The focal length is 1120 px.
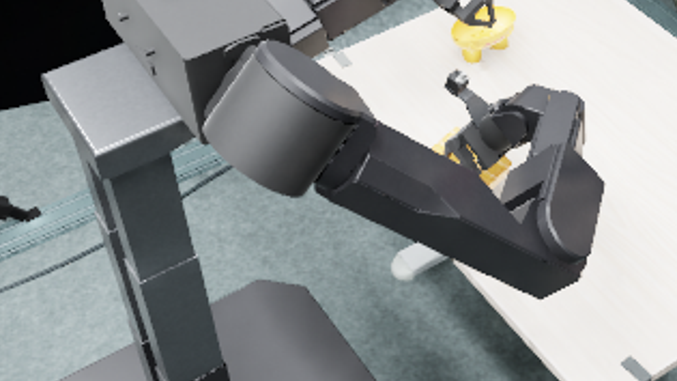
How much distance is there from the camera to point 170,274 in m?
1.360

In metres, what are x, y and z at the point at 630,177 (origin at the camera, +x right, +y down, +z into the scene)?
(0.446, -0.019, 1.683)

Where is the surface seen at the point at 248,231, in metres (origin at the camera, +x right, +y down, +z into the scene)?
(-0.196, 0.088, 2.495)

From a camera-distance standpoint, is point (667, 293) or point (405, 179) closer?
point (405, 179)

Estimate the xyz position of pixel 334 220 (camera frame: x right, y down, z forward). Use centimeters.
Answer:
(-0.8, 6.6, 249.8)

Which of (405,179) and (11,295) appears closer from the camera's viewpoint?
(405,179)

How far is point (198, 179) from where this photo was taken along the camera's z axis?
261.4 centimetres

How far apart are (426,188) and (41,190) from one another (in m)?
1.665

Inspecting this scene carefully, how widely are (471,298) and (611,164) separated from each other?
0.688 m

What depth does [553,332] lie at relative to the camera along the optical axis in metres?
1.503

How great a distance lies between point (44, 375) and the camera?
7.479 ft

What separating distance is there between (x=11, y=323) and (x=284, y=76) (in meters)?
1.519

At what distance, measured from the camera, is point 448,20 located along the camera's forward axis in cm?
197.1

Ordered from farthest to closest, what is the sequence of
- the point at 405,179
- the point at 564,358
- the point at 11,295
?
the point at 11,295
the point at 564,358
the point at 405,179

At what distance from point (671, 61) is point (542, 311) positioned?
580 mm

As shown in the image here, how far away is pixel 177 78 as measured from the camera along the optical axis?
1.143 meters

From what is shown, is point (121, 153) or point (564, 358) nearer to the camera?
point (121, 153)

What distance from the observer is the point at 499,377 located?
218.9 cm

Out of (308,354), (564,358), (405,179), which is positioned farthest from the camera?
(308,354)

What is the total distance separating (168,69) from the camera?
116.0 centimetres

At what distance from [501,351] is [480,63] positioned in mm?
641

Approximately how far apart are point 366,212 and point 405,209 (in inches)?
1.56

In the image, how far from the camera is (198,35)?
110.9cm
